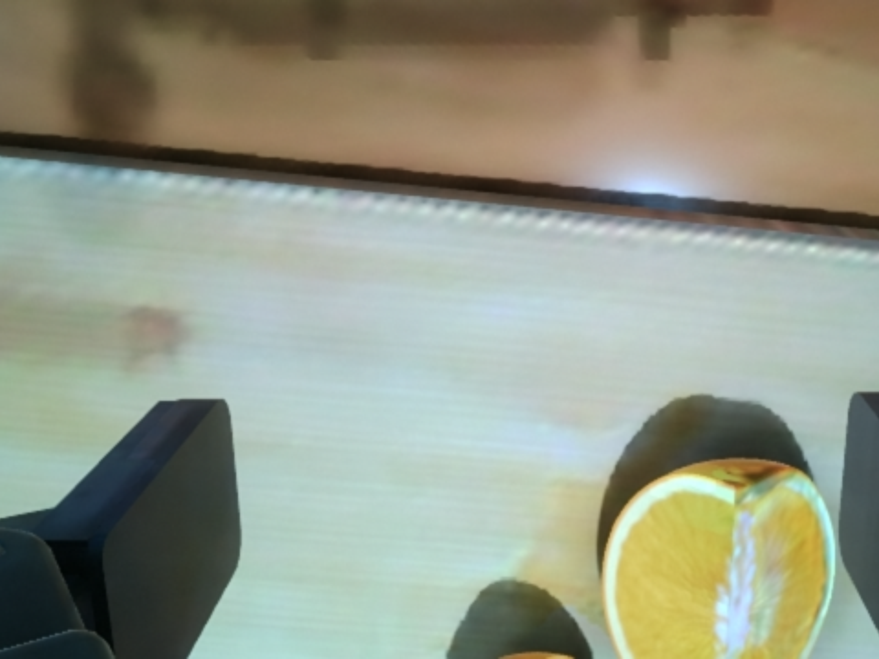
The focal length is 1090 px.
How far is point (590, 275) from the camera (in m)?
0.286
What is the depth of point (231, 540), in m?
0.129
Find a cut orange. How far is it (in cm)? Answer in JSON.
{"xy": [751, 584], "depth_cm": 27.2}
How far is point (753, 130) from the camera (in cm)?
29.1
